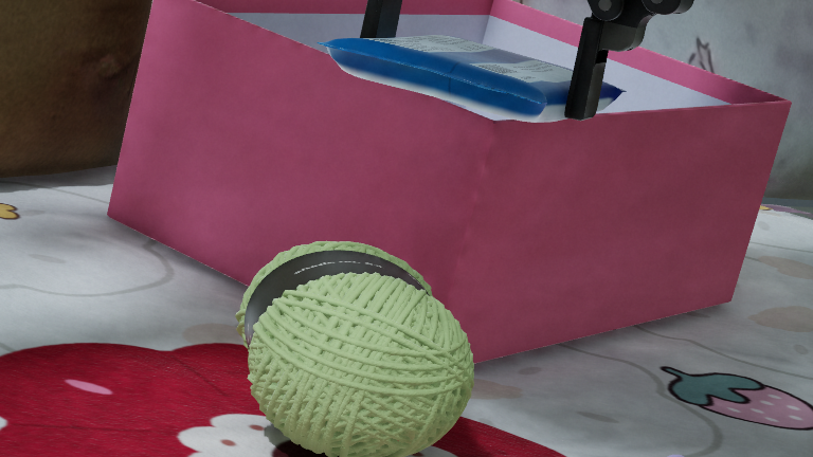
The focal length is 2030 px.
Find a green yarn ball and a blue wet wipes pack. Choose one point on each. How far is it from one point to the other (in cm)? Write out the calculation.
Green yarn ball: pixel (338, 315), depth ≈ 69.0 cm
Blue wet wipes pack: pixel (498, 72), depth ≈ 72.2 cm
Gap across the image ≈ 10.2 cm
Depth gap = 72.2 - 69.0 = 3.2 cm
Straight-line distance = √(gap across the image² + depth gap²) = √(10.2² + 3.2²) = 10.7 cm
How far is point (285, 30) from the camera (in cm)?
101.4
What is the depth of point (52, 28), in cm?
94.9
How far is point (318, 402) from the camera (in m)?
0.686
